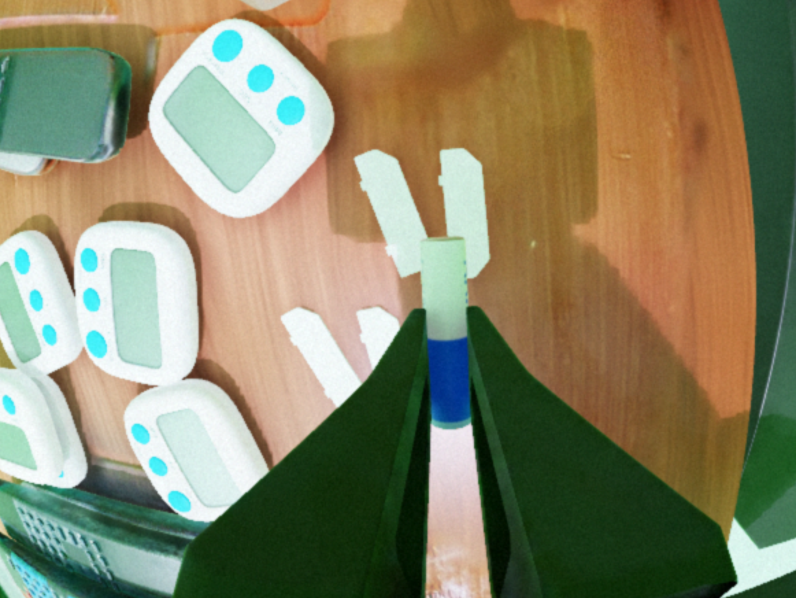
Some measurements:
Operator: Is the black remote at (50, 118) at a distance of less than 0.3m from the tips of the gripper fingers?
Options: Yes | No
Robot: Yes
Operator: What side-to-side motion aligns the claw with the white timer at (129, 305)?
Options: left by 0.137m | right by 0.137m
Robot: left by 0.137m
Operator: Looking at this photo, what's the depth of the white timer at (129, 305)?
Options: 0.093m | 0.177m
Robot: 0.177m
